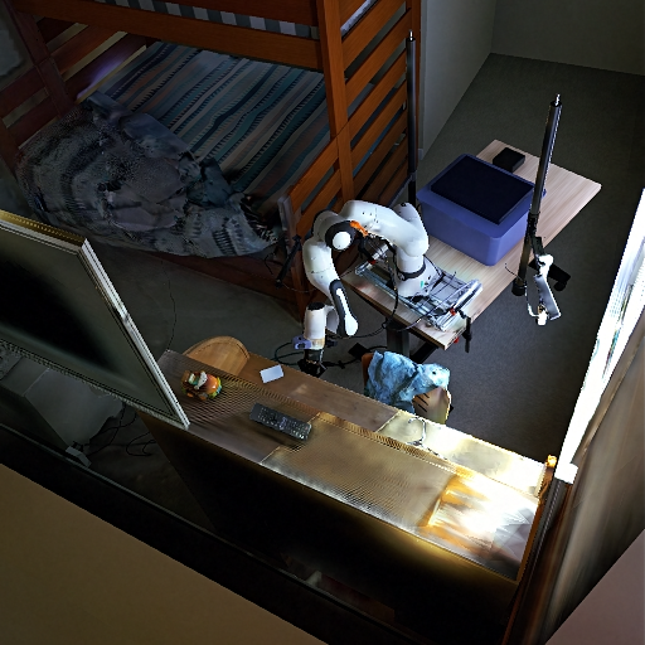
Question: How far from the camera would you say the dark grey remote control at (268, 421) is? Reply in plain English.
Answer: Estimated at 1.86 metres.

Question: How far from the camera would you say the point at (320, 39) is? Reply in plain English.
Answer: Estimated at 2.73 metres.

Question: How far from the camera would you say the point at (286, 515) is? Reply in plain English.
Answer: Estimated at 2.09 metres.

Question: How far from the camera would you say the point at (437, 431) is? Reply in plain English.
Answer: Estimated at 2.27 metres.

